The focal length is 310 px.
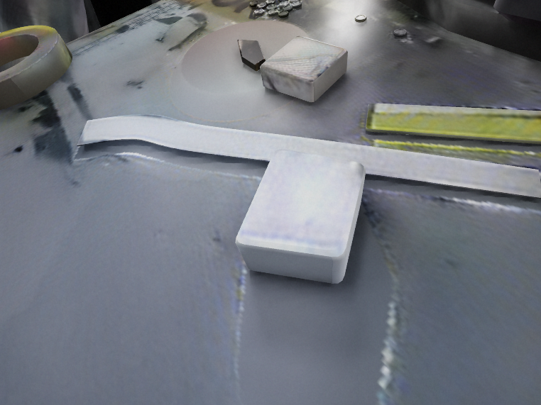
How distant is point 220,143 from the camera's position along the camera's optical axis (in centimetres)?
20.2

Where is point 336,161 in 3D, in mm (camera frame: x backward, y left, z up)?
(-147, -31, 19)

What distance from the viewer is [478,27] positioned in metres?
0.231

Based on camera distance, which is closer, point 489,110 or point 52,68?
point 489,110

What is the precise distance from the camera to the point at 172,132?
21.6cm

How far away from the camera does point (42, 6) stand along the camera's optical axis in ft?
1.279

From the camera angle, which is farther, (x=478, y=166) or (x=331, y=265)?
(x=478, y=166)

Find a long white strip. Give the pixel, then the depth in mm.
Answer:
[213, 140], 205 mm

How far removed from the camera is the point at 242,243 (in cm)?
13.0

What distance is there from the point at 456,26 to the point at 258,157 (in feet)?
0.638

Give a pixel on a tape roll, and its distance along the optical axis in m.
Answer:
(13, 86), 0.269 m

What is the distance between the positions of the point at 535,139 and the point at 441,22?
0.139 m

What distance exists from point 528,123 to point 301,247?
15.8 cm

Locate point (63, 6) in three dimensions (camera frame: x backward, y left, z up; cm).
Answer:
(-40.4, 26.8, 25.5)

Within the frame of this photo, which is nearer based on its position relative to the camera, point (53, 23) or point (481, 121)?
point (481, 121)

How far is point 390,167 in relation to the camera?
0.568 feet

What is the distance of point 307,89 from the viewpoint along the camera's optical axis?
0.212 metres

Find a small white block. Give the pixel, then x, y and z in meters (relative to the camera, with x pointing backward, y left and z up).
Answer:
(297,199), at (-0.138, -0.012, 0.001)

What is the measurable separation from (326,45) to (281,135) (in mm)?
86

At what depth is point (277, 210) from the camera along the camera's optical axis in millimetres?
136
